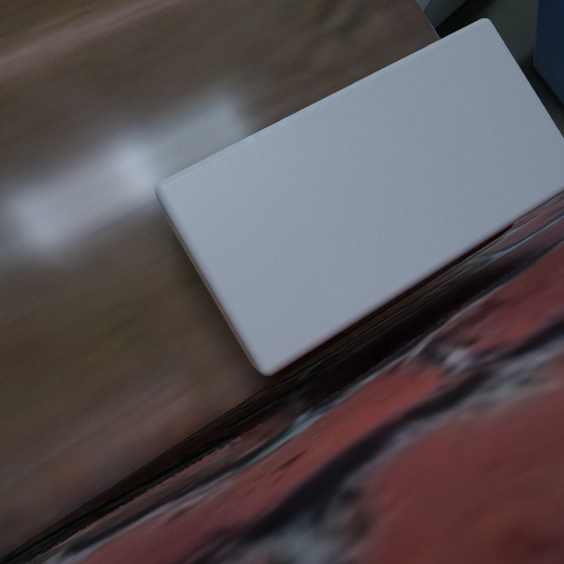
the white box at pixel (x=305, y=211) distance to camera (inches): 5.7
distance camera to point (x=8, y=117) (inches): 7.3
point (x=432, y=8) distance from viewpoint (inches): 40.1
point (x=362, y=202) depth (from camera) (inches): 5.8
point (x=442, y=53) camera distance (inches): 6.3
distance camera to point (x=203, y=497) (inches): 5.9
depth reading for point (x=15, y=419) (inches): 6.7
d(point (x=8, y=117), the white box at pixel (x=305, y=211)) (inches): 5.4
